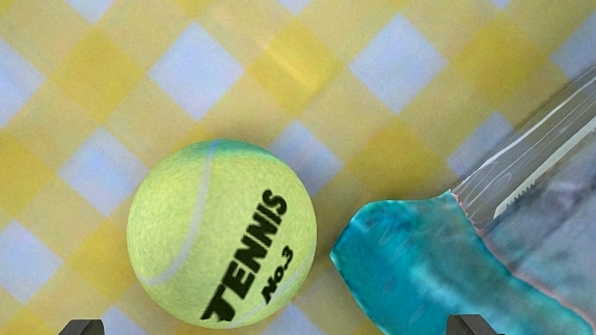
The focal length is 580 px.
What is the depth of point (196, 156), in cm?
18.4
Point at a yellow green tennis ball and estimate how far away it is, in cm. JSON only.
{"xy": [199, 247], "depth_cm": 17.1}
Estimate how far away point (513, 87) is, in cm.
22.4
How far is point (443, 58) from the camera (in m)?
0.22
